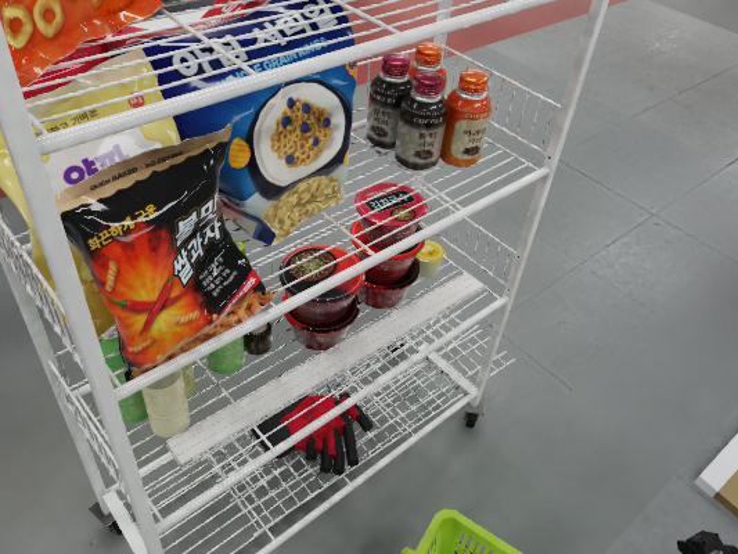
What's the depth to the black snack bag at (x=121, y=227)? Use cm. A rough figure will do. Answer in JSON.
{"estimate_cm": 54}

What's the additional depth of point (x=615, y=405) compared with the noodle bowl at (x=337, y=331)? Use cm. A rough figure will do. Answer in JSON.
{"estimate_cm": 50}

Depth of the price rail at (x=209, y=434) from the viewer? Use cm. A rough figure will do. Answer in JSON.
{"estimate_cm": 87}

quick q: point (x=586, y=362) under 60 centimeters from the cam? Answer in JSON.
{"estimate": false}

Point (x=110, y=502) further away than point (x=24, y=356)? Answer in JSON.
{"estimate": false}

Which has more distance from the camera: point (x=150, y=177) or point (x=177, y=549)? Answer in JSON.
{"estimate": "point (x=177, y=549)"}

How far away from the viewer does point (x=380, y=525) sit? Use cm. A rough figure will do. Answer in JSON.
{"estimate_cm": 119}

Estimate, in the real 3D scene, the distance from the black snack bag at (x=121, y=227) to the noodle bowl at (x=337, y=331). Use cm. A rough figure will do. Answer in JSON.
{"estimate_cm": 46}

